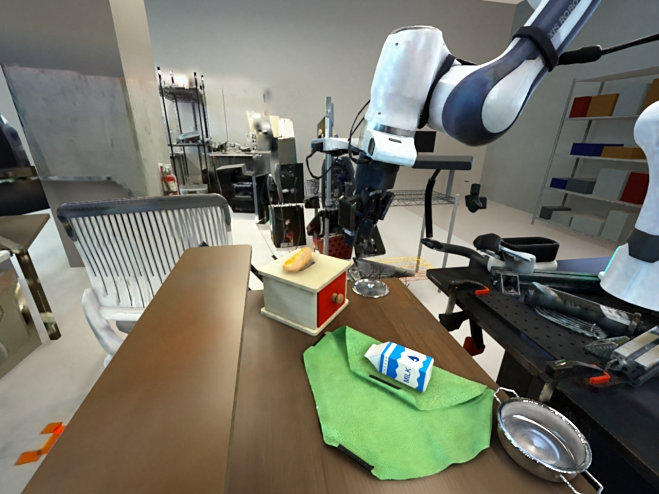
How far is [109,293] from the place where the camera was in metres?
0.918

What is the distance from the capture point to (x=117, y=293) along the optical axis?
36.07 inches

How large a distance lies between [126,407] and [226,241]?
0.767 metres

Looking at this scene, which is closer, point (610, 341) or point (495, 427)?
point (495, 427)

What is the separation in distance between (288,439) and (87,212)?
0.771m

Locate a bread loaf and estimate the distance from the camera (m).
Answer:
(288, 266), 0.588 m

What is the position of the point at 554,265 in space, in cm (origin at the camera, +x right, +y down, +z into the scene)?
(59.4, 5.0, 76.3)

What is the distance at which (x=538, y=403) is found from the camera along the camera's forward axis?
40.7 centimetres

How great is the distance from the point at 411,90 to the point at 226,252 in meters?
0.481

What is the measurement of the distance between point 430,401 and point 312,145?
0.448 m

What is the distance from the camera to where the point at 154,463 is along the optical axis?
235 millimetres

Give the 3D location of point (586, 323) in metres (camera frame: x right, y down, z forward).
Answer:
(0.492, 0.147, 0.553)

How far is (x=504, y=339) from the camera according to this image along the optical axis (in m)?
0.547

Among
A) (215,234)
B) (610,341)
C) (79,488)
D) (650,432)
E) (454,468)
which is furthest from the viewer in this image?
(215,234)

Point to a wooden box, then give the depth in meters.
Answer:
(304,311), 0.580 meters

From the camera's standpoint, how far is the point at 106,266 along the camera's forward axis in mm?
887

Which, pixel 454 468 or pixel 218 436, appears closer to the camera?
pixel 218 436

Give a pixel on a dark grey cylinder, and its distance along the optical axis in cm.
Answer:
(601, 326), 54.1 cm

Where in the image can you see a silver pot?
(561,447)

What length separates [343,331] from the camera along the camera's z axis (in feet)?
1.860

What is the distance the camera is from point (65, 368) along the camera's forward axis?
138.3 cm
